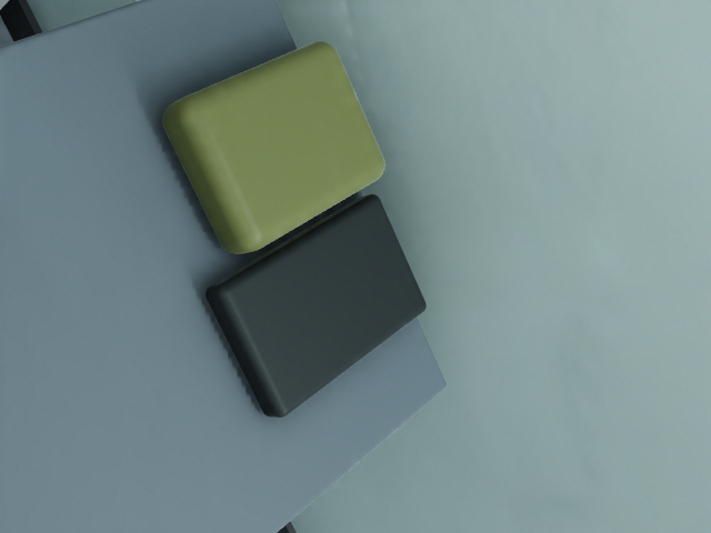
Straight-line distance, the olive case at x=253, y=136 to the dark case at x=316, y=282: 13.2 cm.
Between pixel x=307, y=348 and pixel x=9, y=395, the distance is 23.1 cm.
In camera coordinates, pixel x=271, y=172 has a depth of 70.0 cm.
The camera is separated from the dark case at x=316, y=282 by 74.0 cm.
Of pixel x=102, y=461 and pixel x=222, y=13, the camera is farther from pixel x=222, y=13.
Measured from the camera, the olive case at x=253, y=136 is 69.3 cm away.
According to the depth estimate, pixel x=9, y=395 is 60.8 cm from the camera.
